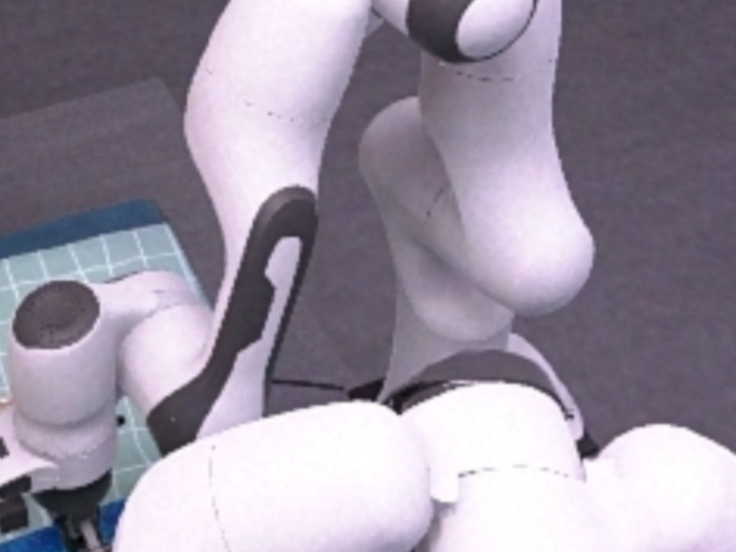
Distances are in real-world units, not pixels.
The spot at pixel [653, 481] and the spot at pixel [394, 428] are 159 mm apart.
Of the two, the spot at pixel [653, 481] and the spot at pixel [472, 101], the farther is the spot at pixel [472, 101].
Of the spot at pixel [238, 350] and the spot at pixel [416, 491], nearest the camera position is the spot at pixel [416, 491].
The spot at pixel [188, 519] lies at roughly 967 mm from the camera.
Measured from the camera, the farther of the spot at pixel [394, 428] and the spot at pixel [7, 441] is the spot at pixel [7, 441].
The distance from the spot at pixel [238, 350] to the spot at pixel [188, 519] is 322 mm.
